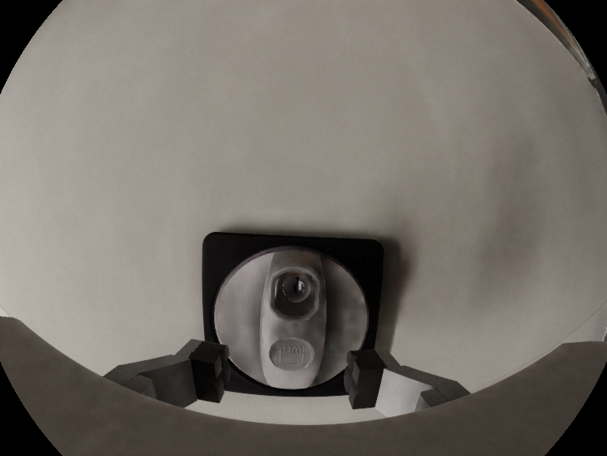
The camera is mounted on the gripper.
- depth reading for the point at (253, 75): 4.3 inches
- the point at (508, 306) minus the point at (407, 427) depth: 3.4 inches
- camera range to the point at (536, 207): 4.6 inches
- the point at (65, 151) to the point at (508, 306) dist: 13.9 inches
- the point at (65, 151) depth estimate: 3.9 inches
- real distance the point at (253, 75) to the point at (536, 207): 9.1 inches
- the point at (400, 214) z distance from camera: 4.3 inches
